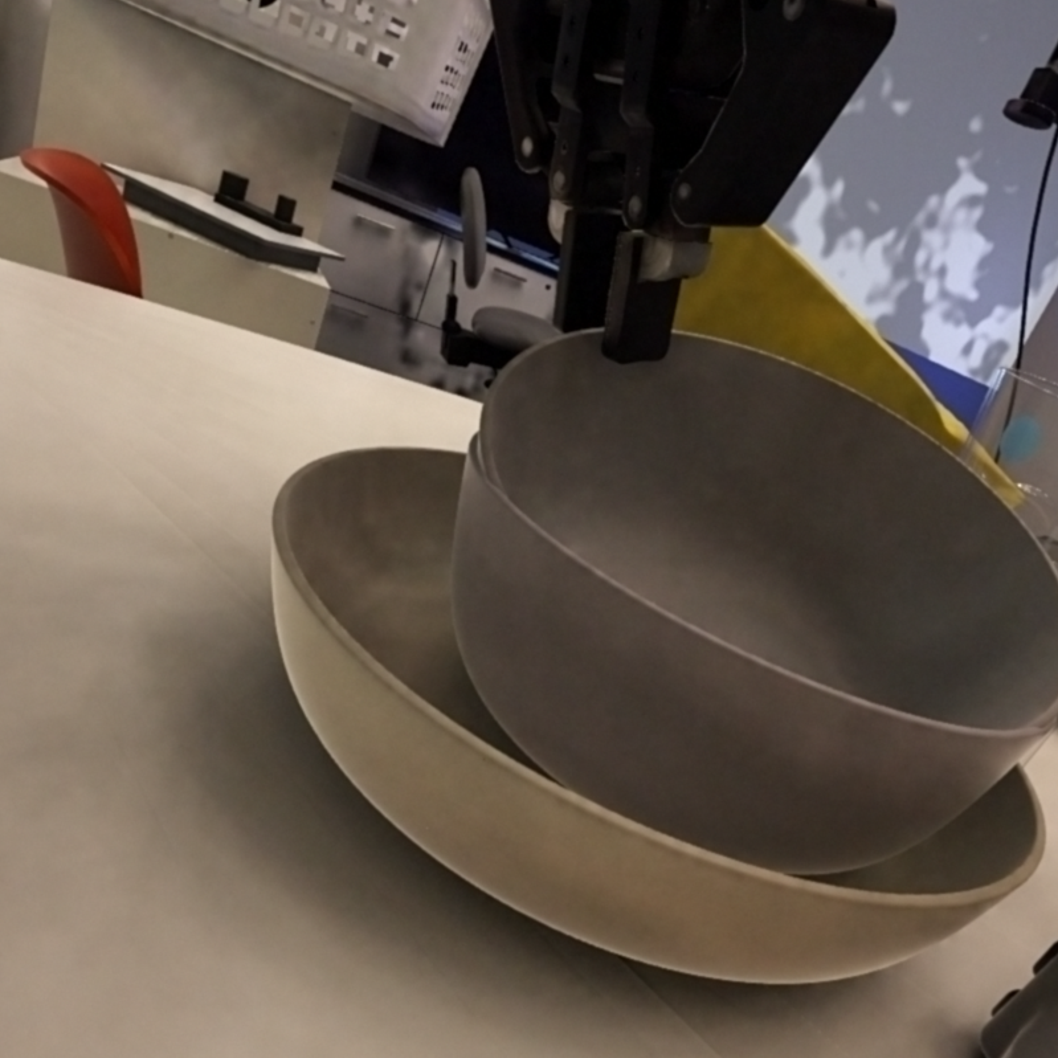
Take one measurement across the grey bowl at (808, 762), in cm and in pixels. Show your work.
Actual size ≈ 12.9 cm
Opposite edges: (451, 574), (949, 822)
Size in pixels = √((949 − 451)² + (822 − 574)²) = 556 px
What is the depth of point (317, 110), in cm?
146.5
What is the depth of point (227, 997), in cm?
14.6
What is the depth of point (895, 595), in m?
0.30
